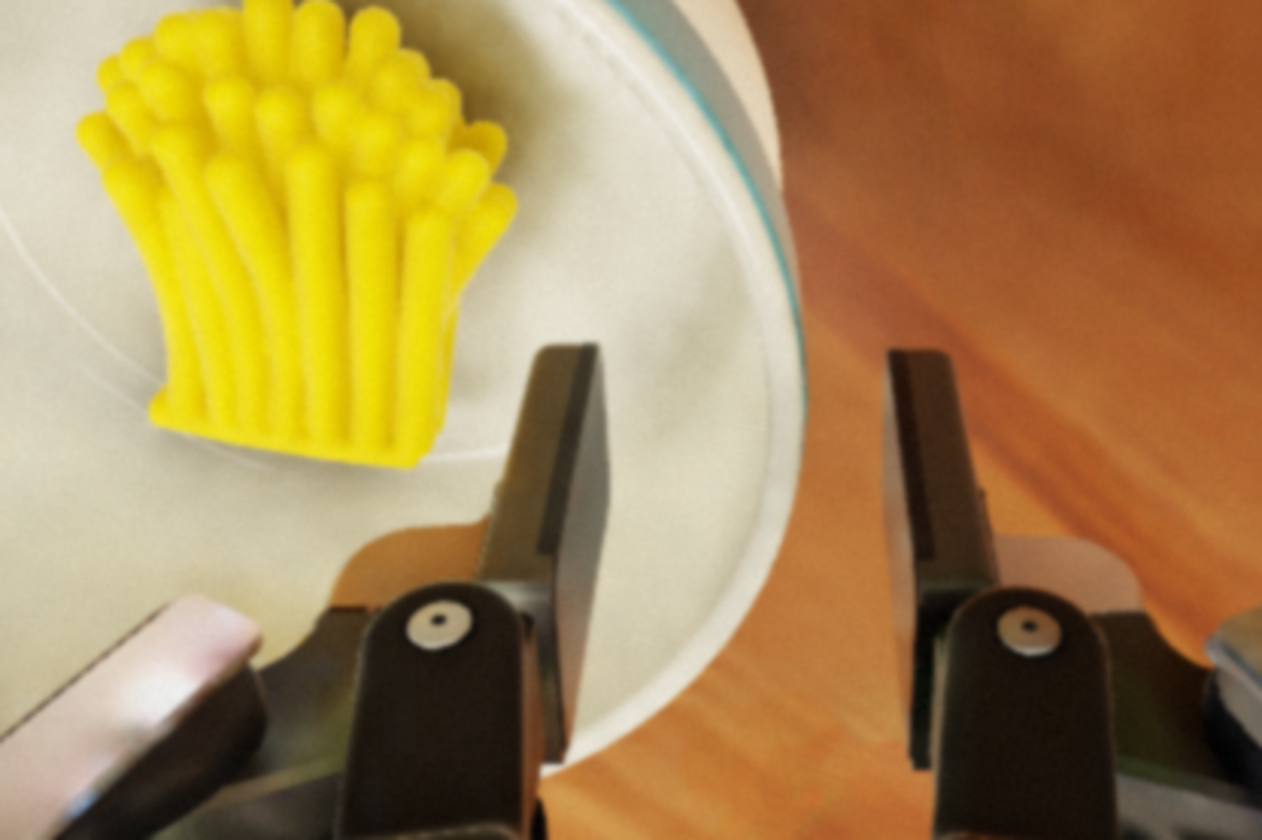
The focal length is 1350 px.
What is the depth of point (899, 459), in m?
0.12
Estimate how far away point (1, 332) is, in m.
0.19
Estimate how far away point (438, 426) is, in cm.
19.4
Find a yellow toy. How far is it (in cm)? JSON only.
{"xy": [244, 159], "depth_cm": 15.8}
